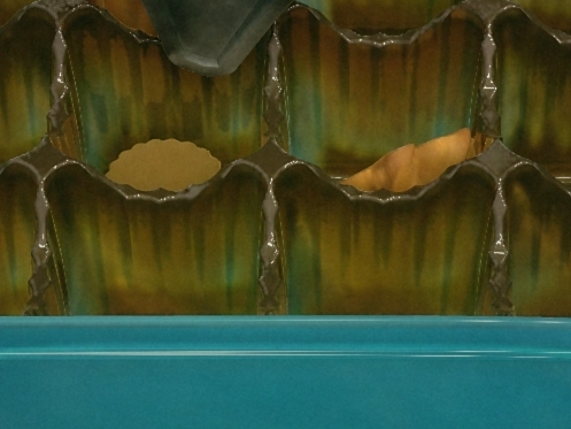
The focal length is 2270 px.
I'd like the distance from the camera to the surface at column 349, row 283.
roughly 45.3 cm

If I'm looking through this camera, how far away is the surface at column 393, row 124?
roughly 48.1 cm

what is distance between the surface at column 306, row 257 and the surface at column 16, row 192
roughly 5.8 cm

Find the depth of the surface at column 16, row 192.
roughly 43.6 cm

